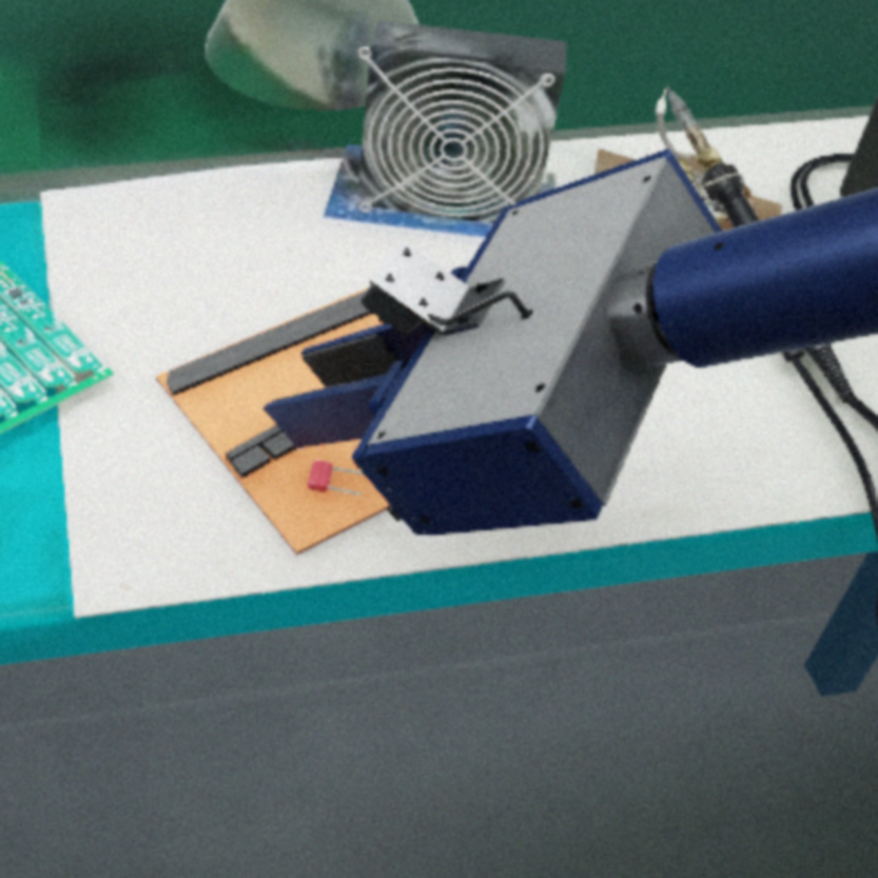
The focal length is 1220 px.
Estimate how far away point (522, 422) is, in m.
0.390
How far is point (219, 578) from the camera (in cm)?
54.3
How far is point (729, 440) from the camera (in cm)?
61.0
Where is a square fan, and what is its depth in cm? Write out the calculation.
Position in the image: (484, 148)
Edge pixels: (447, 218), (465, 29)
Apparent size = √((465 - 447)² + (218 - 29)²) = 190 px
True size ≈ 11.2 cm
Distance = focal length · true size / apparent size = 1220 · 11.2 / 190 = 71.9 cm
